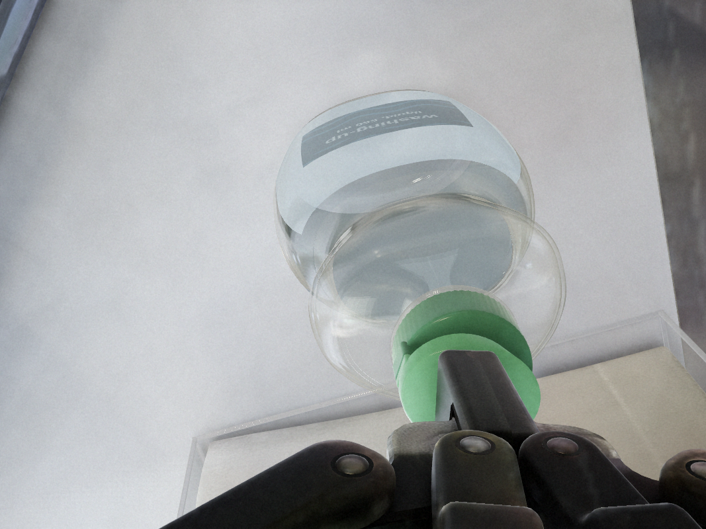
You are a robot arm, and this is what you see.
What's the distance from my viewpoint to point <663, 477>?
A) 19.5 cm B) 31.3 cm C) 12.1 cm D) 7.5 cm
C
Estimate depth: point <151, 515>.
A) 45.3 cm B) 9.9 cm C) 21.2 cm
A
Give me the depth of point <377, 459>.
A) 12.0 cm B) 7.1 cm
A
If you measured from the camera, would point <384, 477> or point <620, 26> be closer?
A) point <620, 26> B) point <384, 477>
B
